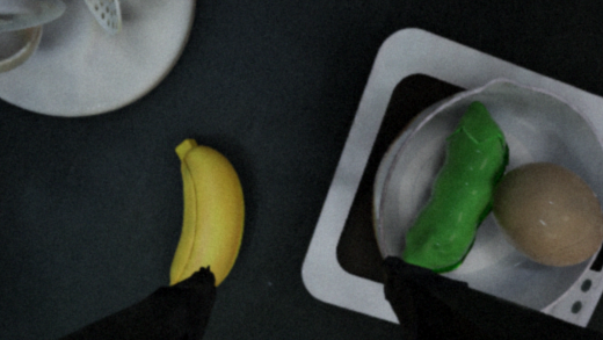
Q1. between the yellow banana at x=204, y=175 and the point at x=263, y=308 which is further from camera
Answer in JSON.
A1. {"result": "point at x=263, y=308"}

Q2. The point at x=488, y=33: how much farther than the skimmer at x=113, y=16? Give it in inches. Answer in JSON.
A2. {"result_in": 2.3}

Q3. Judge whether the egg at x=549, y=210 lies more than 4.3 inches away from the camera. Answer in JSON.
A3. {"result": true}

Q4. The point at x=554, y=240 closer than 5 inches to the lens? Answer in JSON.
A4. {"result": false}

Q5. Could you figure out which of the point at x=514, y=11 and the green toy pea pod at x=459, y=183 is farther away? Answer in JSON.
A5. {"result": "point at x=514, y=11"}

